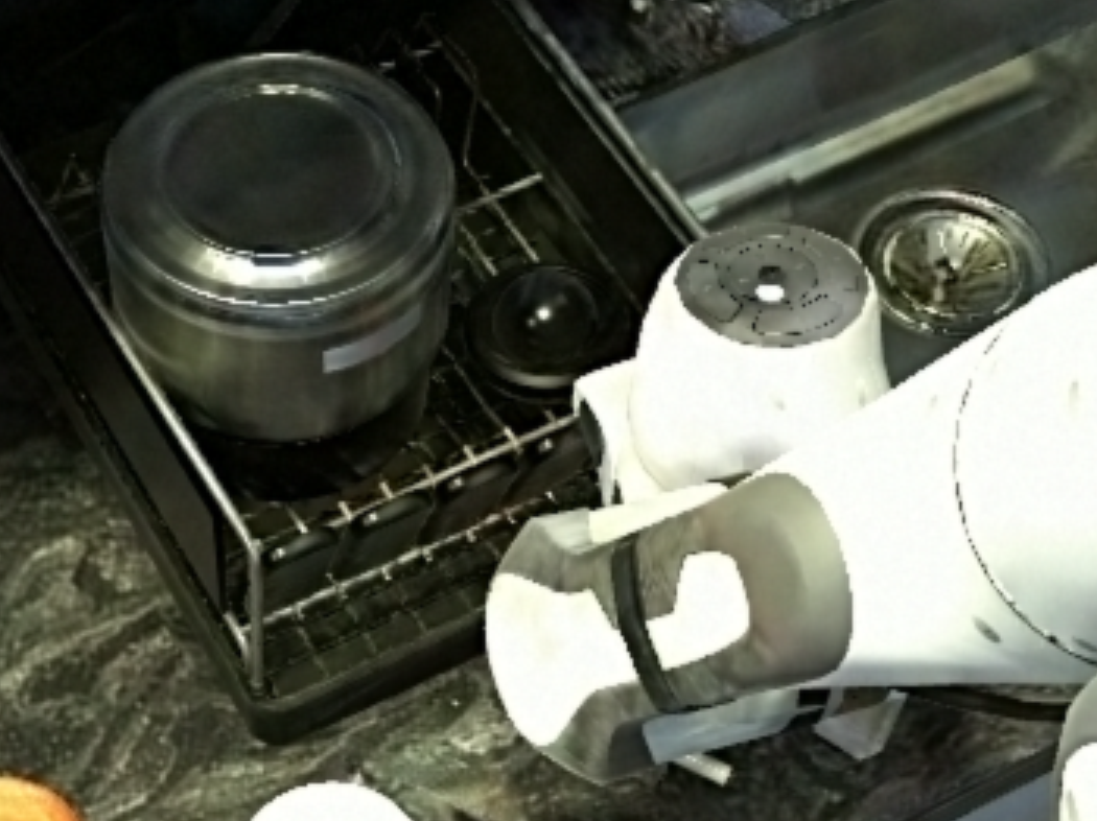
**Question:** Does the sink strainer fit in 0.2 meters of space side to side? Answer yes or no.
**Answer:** yes

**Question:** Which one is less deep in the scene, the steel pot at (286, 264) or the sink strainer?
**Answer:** the steel pot

